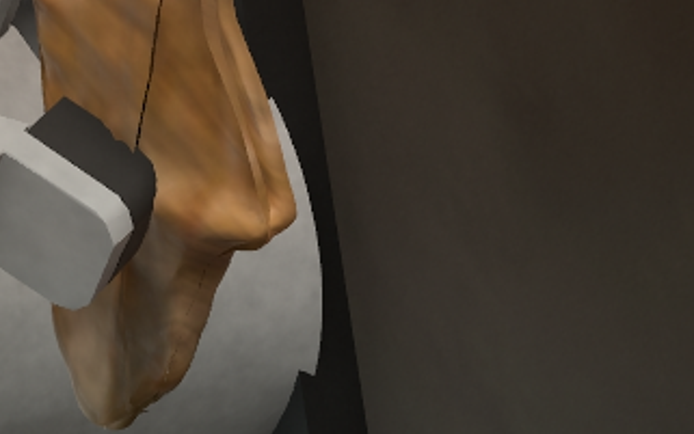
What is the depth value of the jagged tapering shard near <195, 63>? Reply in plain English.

The camera sees the jagged tapering shard near <195, 63> at a depth of 482 mm.

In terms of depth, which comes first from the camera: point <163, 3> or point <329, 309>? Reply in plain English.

Of point <163, 3> and point <329, 309>, nearest the camera position is point <163, 3>.

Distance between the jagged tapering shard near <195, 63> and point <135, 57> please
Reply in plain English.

The distance from the jagged tapering shard near <195, 63> to point <135, 57> is 8 mm.

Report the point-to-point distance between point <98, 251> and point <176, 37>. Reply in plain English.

Point <98, 251> and point <176, 37> are 28 mm apart.

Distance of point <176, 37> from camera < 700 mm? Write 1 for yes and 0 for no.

1

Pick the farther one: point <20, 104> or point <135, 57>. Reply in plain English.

Of point <20, 104> and point <135, 57>, the one farther from the camera is point <20, 104>.

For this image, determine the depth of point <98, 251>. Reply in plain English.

Measured from the camera, point <98, 251> is 486 mm away.

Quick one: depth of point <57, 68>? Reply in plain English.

The estimated depth of point <57, 68> from the camera is 497 mm.

